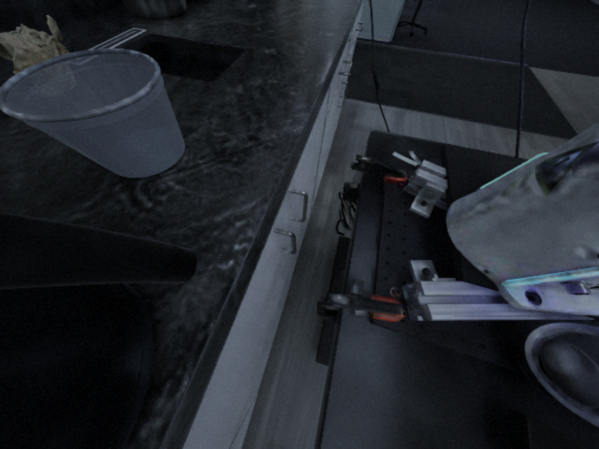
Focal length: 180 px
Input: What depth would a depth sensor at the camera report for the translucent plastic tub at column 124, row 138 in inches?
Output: 6.2 in
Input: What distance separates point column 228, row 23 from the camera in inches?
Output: 17.2 in
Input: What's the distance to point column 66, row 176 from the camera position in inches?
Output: 7.9 in
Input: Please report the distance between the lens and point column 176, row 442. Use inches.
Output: 4.9 in
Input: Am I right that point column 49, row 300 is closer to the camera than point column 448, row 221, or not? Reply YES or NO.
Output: YES
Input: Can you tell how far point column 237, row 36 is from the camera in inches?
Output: 15.8 in
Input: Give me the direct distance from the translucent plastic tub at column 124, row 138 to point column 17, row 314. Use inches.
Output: 5.6 in
